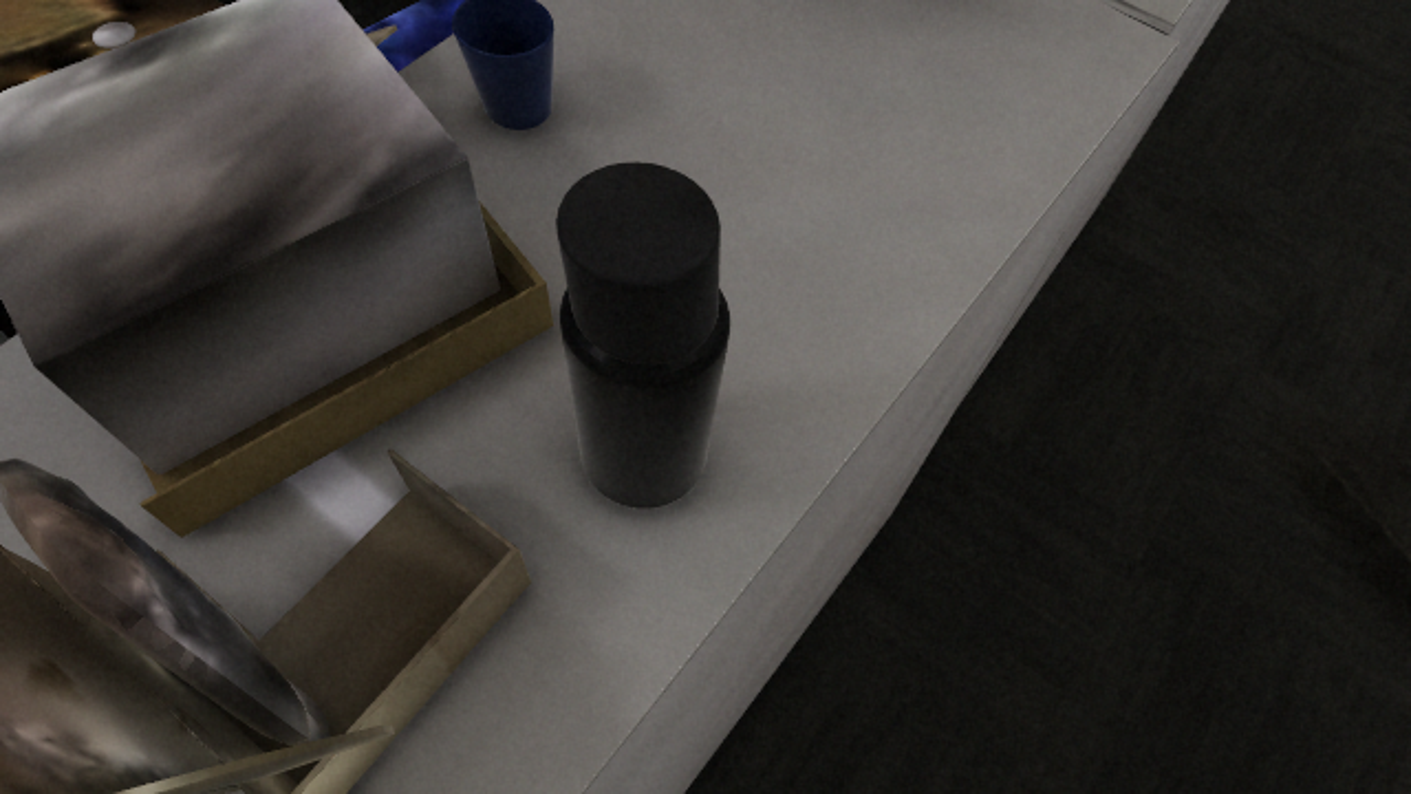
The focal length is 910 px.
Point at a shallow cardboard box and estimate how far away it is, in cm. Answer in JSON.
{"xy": [492, 320], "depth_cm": 55.3}
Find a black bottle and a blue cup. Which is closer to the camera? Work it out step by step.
Black bottle: pixel (629, 226), depth: about 36.3 cm
Blue cup: pixel (501, 76), depth: about 62.9 cm
Compare the depths: 36.3 < 62.9
Answer: black bottle
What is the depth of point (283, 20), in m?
0.545
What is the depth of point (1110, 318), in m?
1.933
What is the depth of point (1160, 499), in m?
1.732
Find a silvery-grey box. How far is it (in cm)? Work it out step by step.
Location: (283, 151)
Opposite edges: (11, 321), (420, 99)
Size in the image = sqrt((420 - 11)^2 + (321 - 99)^2) = 465 px
Real size: about 23.1 cm
Depth = focal length * real size / size in the image = 910 * 23.1 / 465 = 45.2 cm
